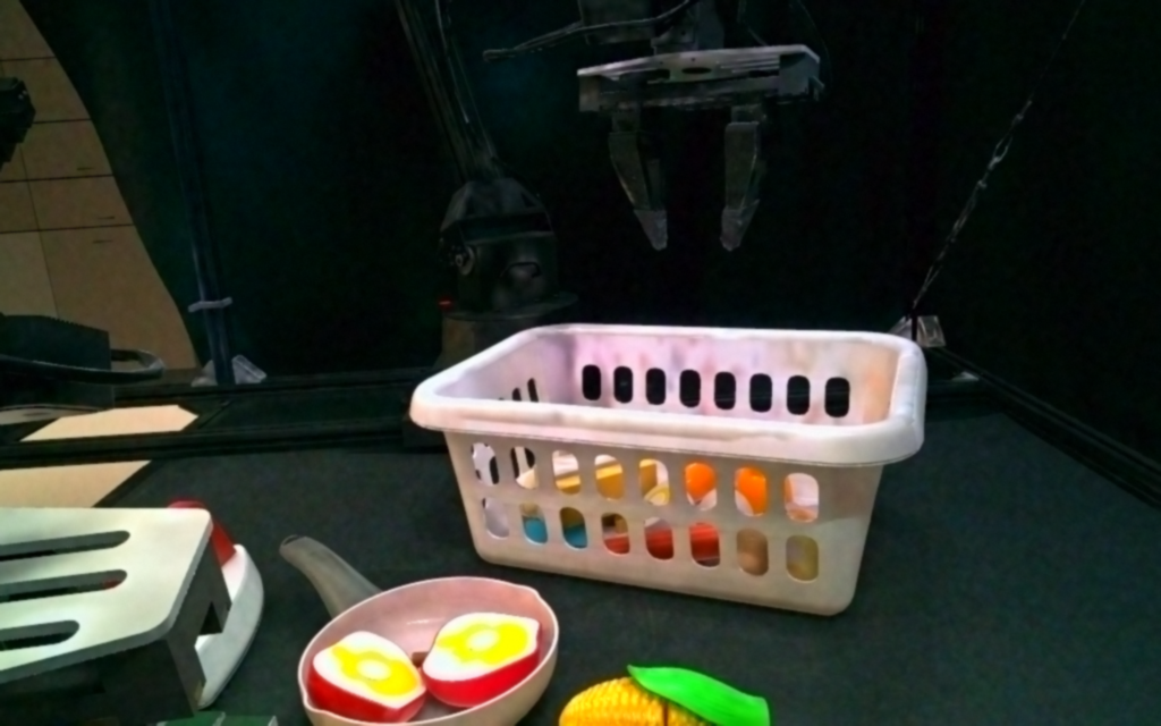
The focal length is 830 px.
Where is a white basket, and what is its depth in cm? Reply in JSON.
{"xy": [846, 444], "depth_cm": 37.0}
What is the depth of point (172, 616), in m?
0.171
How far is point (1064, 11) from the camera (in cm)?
63.1
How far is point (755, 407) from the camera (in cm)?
73.9
